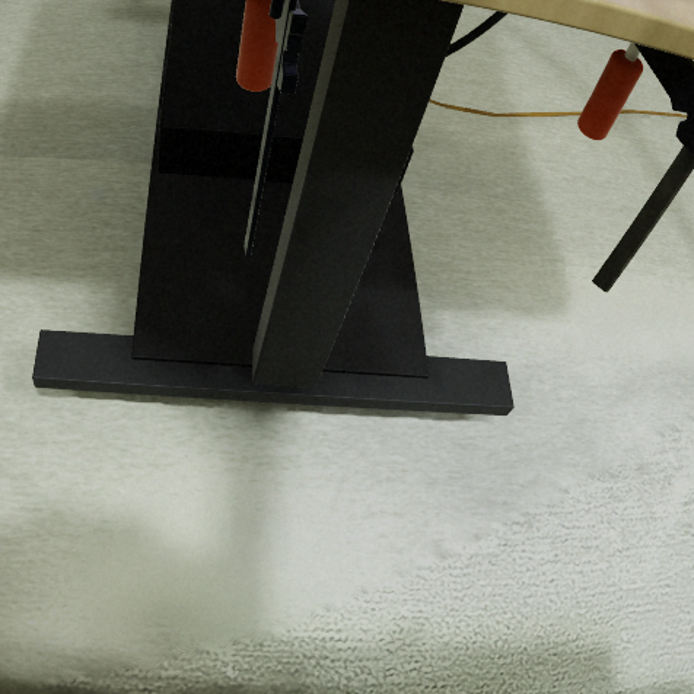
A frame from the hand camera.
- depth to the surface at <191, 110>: 40 inches
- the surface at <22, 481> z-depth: 35 inches
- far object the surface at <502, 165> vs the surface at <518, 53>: The surface at <518, 53>
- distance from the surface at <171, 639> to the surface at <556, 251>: 35 inches
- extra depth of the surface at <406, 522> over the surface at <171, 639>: 6 inches
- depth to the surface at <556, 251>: 52 inches
